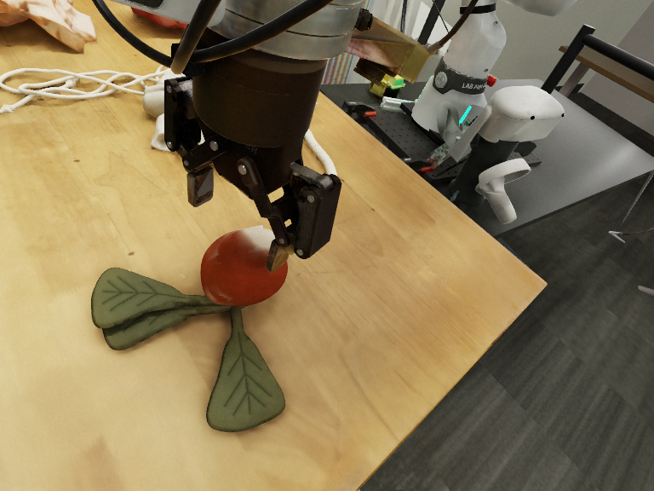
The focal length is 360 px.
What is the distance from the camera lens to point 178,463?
262 mm

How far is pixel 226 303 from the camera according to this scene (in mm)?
321

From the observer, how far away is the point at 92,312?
29.6 cm

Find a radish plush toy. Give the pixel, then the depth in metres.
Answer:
[233,274], 0.305 metres

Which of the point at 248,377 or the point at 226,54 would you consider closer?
the point at 226,54

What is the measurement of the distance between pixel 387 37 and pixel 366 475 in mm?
318

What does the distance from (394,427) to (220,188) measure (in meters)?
0.336

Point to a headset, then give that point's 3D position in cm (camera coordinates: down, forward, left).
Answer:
(516, 107), at (-24.9, 65.1, -34.3)

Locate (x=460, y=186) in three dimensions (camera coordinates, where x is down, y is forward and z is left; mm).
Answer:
(-130, 789, -292)

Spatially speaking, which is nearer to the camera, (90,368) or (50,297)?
(90,368)

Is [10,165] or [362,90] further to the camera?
[362,90]

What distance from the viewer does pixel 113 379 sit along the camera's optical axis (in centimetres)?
28.7

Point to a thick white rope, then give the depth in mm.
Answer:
[312, 140], 566 mm

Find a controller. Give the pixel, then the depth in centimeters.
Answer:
[504, 210], 70.2 centimeters

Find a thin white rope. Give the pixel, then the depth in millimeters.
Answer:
[85, 95], 503 millimeters

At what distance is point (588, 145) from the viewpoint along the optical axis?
124.7cm

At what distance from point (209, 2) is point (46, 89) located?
0.518m

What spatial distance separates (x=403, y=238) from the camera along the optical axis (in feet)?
1.606

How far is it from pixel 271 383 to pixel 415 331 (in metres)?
0.172

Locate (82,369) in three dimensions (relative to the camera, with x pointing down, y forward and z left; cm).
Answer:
(9.8, 28.5, 19.4)

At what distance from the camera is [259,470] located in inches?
10.71

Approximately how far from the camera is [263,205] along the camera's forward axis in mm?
243
